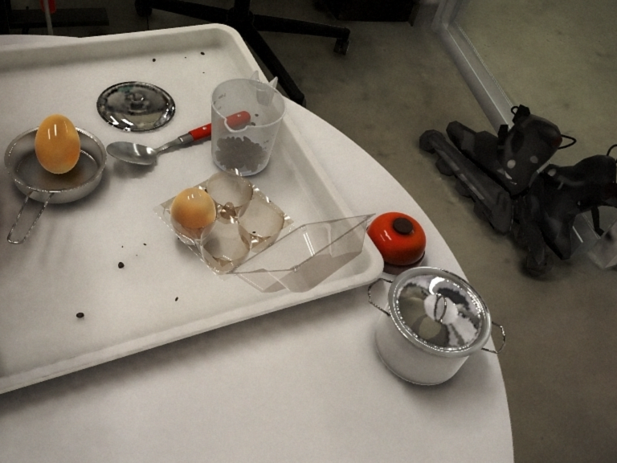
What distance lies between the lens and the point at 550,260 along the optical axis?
1.720 meters

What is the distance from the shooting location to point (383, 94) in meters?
2.115

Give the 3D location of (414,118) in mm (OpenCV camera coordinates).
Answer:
(334, -357, 2066)

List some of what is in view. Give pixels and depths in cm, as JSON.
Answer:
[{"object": "small steel pan", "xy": [41, 181], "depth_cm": 68.3}, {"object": "swivel chair", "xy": [247, 21], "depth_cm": 196.6}, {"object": "egg carton", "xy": [254, 256], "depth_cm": 62.1}, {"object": "clear jug", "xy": [259, 105], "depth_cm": 75.0}]

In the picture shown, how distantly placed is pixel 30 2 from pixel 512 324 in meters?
1.742

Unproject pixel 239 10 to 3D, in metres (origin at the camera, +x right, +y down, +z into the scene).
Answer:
(-0.208, -0.664, 1.949)

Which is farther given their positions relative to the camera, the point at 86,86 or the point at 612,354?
the point at 612,354

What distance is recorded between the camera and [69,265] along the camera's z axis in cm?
62.6

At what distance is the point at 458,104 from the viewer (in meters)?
2.162

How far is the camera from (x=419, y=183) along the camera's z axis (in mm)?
1879

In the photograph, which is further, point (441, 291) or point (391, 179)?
point (391, 179)

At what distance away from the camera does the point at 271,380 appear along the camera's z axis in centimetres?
59.7

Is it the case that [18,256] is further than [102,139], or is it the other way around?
[102,139]

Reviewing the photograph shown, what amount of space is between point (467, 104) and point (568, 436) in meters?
1.131

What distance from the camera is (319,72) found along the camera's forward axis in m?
2.121

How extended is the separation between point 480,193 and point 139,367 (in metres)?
1.411

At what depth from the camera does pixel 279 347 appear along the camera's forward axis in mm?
621

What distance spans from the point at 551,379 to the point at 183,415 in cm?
120.8
